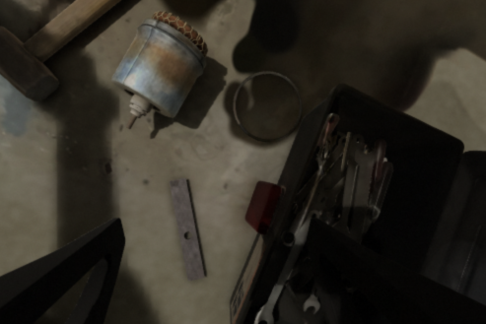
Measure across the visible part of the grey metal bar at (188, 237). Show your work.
Actual span ≈ 14.4 cm
Opposite edges: (177, 179), (196, 279)
Span in the image = √((196 − 177)² + (279 − 179)²) = 102 px
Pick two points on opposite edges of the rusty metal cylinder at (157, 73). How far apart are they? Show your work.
Actual span ≈ 14.3 cm
Opposite edges: (130, 128), (184, 21)
Span in the image = √((184 − 130)² + (128 − 21)²) = 120 px
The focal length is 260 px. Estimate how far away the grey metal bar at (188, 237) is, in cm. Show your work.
Distance from the camera = focal length × actual span / span in the image = 260 × 14.4 / 102 = 36.7 cm
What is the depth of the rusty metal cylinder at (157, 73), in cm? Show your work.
Distance from the camera = focal length × actual span / span in the image = 260 × 14.3 / 120 = 31.0 cm
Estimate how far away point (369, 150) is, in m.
0.38
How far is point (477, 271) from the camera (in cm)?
31.7
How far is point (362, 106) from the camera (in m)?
0.32
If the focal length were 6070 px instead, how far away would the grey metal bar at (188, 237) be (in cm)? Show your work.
Distance from the camera = focal length × actual span / span in the image = 6070 × 14.4 / 102 = 856.9 cm
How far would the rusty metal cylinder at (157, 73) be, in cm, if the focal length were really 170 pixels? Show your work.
Distance from the camera = focal length × actual span / span in the image = 170 × 14.3 / 120 = 20.3 cm
